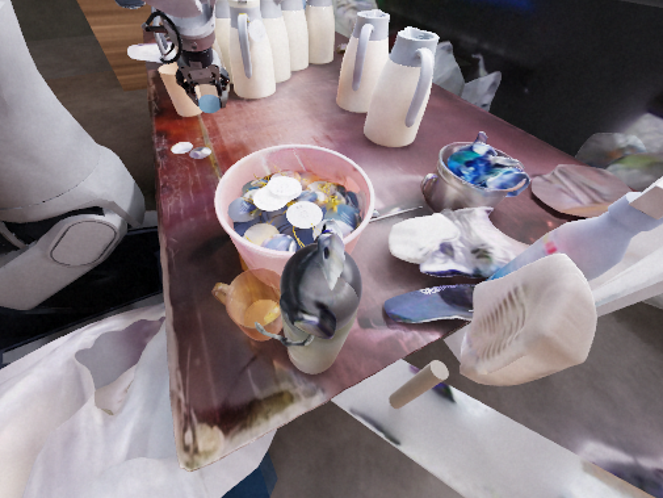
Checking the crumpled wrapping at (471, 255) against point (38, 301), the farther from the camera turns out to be point (38, 301).
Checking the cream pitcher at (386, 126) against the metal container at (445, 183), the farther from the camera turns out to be the cream pitcher.
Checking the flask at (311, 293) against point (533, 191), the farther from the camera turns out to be point (533, 191).
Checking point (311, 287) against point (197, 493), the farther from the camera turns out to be point (197, 493).
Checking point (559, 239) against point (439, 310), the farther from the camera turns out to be point (439, 310).
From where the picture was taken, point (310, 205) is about 0.360 meters away.
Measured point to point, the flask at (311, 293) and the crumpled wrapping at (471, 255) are 0.348 meters apart.
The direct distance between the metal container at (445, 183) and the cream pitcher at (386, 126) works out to 0.243 meters.
